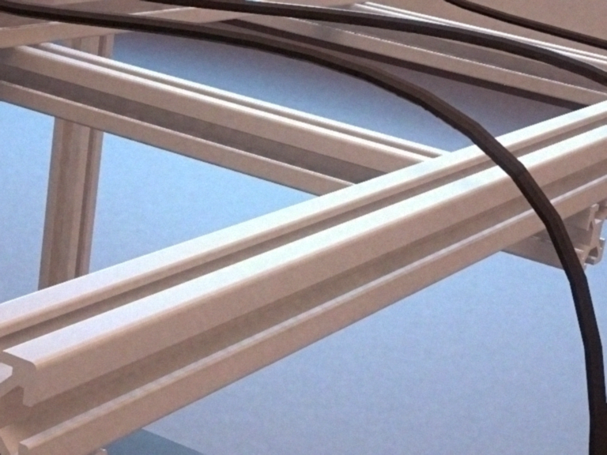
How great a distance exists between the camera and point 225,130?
1.618 ft

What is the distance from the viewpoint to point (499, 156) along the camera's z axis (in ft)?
1.117

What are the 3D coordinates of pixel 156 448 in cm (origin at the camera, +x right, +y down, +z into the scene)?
(-7.3, 11.0, 76.1)

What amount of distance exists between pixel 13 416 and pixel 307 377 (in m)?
1.889

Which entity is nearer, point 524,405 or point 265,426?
point 265,426

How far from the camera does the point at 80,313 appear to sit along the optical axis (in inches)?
9.93

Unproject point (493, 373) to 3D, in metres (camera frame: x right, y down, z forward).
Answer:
(0.276, 0.212, 2.225)

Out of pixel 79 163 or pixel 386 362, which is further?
pixel 386 362

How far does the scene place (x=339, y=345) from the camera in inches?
88.30

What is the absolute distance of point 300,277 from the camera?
0.935 feet

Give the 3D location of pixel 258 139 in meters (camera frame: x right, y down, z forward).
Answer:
(-0.014, -0.028, 0.487)

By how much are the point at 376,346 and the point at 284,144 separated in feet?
5.884

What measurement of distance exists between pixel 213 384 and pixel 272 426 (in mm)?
1690

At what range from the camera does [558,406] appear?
7.020 feet

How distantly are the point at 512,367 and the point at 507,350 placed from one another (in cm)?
7.0

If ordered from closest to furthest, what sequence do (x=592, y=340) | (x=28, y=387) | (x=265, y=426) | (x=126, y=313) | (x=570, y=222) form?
(x=28, y=387), (x=126, y=313), (x=592, y=340), (x=570, y=222), (x=265, y=426)

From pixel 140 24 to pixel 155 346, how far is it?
0.166 meters

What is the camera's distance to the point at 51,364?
0.223 m

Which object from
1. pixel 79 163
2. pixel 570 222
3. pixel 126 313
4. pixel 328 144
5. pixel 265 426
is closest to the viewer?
pixel 126 313

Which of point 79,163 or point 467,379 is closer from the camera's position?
point 79,163

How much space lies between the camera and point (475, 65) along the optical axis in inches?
27.53

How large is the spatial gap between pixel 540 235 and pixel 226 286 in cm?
19.8

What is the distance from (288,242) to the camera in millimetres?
308
